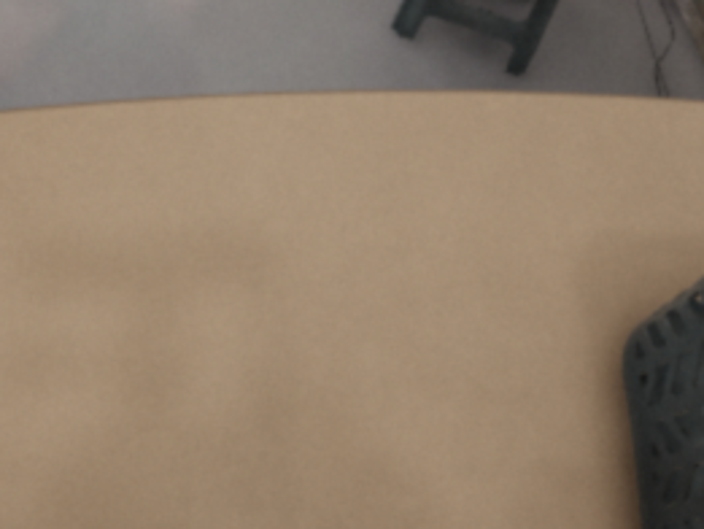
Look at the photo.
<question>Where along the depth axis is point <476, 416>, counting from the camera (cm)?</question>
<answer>20.7 cm from the camera.</answer>
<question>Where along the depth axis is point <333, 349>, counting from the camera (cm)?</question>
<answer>20.5 cm from the camera.</answer>
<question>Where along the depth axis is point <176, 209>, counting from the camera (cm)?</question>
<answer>21.1 cm from the camera.</answer>
